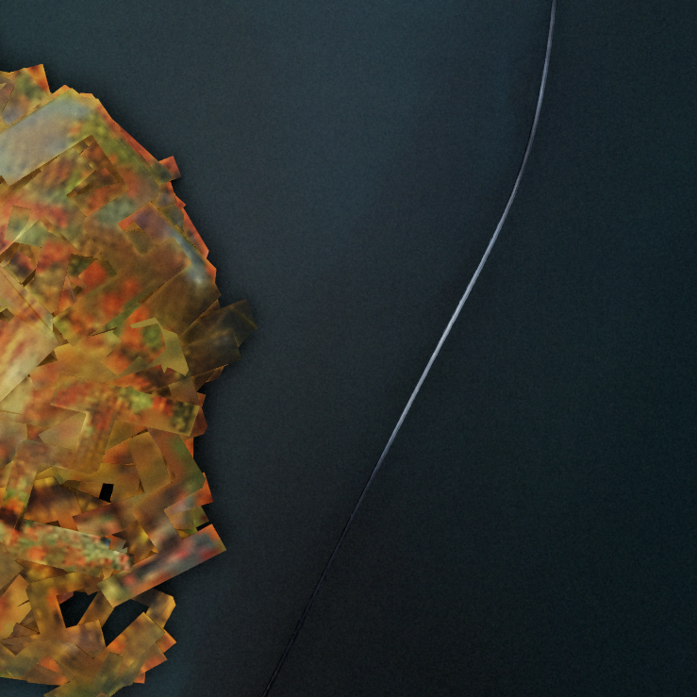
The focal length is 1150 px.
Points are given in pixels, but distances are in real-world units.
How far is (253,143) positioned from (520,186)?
0.041 m

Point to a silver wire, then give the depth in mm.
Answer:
(453,319), 177 mm

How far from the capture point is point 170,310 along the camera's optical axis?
174 millimetres

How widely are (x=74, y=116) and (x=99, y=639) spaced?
82 millimetres

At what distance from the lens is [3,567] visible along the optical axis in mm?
178

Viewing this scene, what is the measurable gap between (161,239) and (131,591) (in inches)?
2.23

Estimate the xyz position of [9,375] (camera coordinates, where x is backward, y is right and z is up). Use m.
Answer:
(-0.167, -0.049, -0.004)

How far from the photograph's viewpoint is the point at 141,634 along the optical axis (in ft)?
0.609

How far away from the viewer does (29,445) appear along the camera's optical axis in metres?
0.170

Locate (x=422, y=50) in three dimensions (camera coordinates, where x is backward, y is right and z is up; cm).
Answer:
(-17.5, 1.1, 4.5)

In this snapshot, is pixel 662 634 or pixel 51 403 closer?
pixel 51 403

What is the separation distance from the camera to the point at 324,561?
18.7 cm

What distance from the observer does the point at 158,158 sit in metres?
0.176

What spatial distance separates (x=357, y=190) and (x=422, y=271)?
1.6 centimetres

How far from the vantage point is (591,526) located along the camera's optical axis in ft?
0.614

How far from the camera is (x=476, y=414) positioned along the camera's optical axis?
7.24 inches
